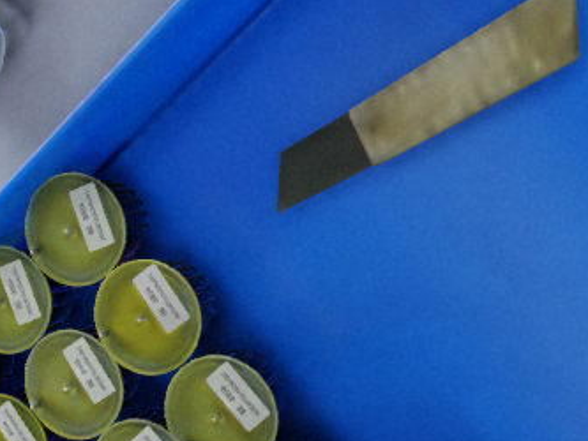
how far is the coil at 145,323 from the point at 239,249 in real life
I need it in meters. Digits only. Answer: 0.040
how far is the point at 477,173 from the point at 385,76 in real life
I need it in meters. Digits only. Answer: 0.040
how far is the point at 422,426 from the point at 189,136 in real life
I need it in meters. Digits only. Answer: 0.118
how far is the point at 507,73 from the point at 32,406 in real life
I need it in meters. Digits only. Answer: 0.177
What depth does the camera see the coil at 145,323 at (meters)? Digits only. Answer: 0.222
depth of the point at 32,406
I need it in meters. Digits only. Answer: 0.231
